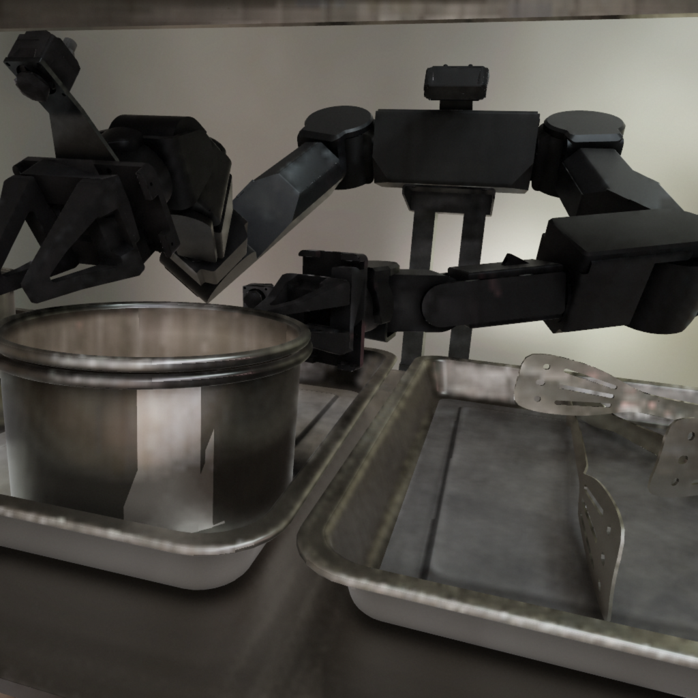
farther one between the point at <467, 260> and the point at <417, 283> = the point at <467, 260>
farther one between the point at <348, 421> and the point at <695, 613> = the point at <348, 421>
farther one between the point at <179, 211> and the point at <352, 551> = the point at <179, 211>
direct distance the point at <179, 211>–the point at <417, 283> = 23 centimetres
